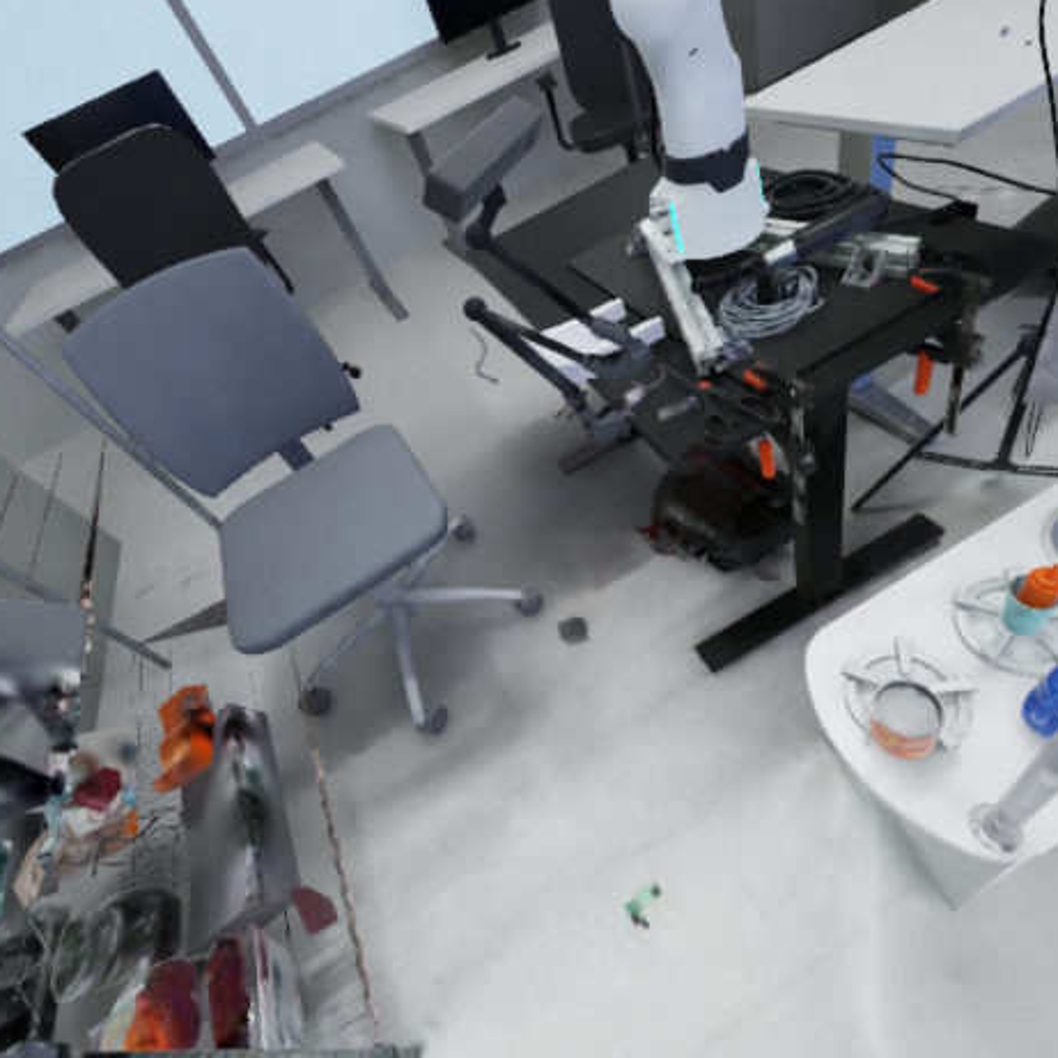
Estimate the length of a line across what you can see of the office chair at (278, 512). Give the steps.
Physical size ~ 47.9 cm
Edges: (220, 562), (385, 424)
Size in pixels = sqrt((385 - 220)**2 + (562 - 424)**2) = 215 px
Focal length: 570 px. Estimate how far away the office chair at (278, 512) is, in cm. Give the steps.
Distance from the camera = focal length * physical size / size in pixels = 570 * 47.9 / 215 = 127.0 cm
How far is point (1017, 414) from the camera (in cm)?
117.0
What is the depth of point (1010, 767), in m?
0.616
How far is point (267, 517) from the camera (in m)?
1.301
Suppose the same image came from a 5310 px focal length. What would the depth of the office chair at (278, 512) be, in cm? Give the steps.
Distance from the camera = focal length * physical size / size in pixels = 5310 * 47.9 / 215 = 1183.0 cm
